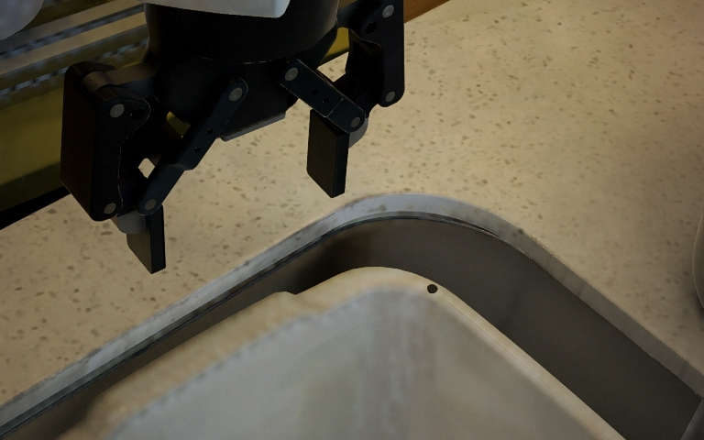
Tell me whether the spot at (342, 33) is closer to the camera than the spot at (591, 193). Yes or no?
=> no
How far does the spot at (464, 128) lie from the point of view of this shot?
=> That's 91.8 cm.
What's the range from the camera to the spot at (525, 402)?
=> 84.5 cm from the camera.
Estimate how far from the lens the spot at (111, 234) is.
=> 81.7 cm or so.
Please report the distance between the lens and the spot at (1, 367).
=> I'd say 74.6 cm.
I want to know how far the spot at (234, 342) is from the camera.
=> 80.8 cm.
what is distance between the spot at (525, 402) and the spot at (464, 128)
=> Looks like 18.1 cm.
How far does the spot at (111, 234) sit from the spot at (1, 367)?
=> About 10.8 cm, straight-line.
